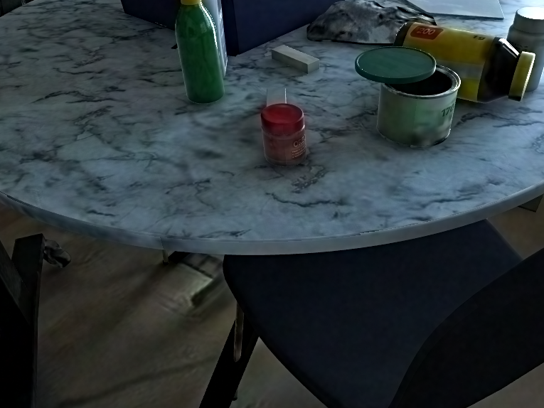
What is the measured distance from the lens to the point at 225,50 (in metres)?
0.696

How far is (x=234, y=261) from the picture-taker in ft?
2.644

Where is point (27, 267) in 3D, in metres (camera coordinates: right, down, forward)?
(-0.626, 0.163, 1.307)

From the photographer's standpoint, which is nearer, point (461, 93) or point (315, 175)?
point (315, 175)

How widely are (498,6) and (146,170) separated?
0.694 metres

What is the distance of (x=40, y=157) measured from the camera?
1.832ft

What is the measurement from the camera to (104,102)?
65.0cm

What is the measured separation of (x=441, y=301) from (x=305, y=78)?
39.5cm

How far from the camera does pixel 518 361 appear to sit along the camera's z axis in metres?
0.438

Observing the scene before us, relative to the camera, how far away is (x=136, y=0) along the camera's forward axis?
0.857 meters

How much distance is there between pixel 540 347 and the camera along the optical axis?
0.439 m

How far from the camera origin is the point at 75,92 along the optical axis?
67.7 cm

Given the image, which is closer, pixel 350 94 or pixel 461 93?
pixel 461 93

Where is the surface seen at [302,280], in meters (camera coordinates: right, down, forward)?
(0.049, 0.121, 0.782)

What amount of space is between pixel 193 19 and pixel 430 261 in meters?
0.522

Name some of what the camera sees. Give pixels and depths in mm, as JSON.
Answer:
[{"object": "chair", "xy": [431, 356], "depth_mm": 376}, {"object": "green pot", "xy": [405, 105], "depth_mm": 505}, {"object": "red lid jar", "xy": [289, 156], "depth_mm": 508}]

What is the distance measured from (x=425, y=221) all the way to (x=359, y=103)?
22.6cm

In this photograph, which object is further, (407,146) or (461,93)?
(461,93)
